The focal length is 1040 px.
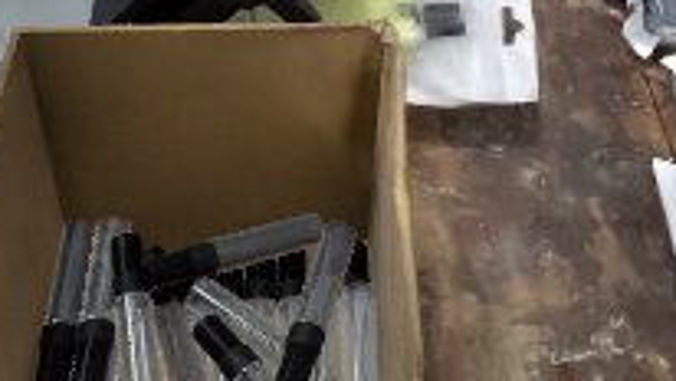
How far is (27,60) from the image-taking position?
1.244ft

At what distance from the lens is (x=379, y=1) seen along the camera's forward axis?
1.611 ft

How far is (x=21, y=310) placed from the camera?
385mm

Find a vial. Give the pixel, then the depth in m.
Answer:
(178, 264), 0.411 m

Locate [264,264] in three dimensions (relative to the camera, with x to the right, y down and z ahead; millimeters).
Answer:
(-29, 30, 441)

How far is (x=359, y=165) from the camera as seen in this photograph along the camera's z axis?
424 millimetres

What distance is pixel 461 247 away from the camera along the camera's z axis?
0.46 metres

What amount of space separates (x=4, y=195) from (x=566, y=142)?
25.7 cm

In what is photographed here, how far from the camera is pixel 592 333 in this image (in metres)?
0.43

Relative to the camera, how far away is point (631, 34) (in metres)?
0.53

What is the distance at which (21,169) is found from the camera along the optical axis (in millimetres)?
378

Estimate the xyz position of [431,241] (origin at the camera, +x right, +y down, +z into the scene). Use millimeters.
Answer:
(42, 23, 464)
